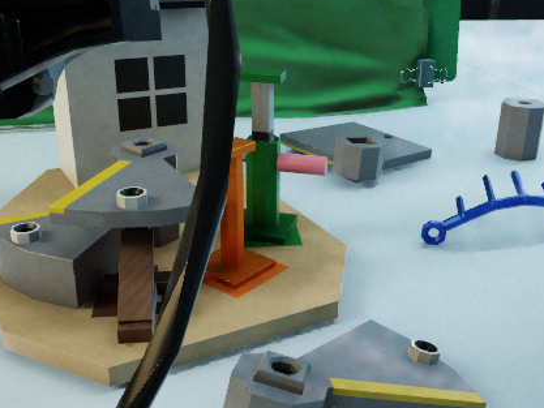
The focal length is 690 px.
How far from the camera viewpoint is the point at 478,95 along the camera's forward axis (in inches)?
33.48

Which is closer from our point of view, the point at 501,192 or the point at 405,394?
the point at 405,394

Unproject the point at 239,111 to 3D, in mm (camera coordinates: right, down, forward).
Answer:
(-34, -98, 736)

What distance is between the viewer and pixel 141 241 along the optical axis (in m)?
0.351

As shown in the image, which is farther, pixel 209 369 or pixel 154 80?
pixel 154 80

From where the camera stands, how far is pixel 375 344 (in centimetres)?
32.2

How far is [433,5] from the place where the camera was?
78.1 centimetres

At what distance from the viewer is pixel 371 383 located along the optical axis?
0.930 feet

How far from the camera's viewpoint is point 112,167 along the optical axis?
0.389 metres

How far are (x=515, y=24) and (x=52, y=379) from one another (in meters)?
1.373

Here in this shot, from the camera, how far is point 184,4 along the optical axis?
47.9cm

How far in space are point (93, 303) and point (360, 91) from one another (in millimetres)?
491

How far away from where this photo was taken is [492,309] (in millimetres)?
381

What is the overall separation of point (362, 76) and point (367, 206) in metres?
0.303

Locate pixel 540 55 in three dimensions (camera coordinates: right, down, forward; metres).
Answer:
(0.446, -0.247, 1.118)

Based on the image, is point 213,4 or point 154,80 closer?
point 213,4

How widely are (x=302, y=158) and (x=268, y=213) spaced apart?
42 millimetres
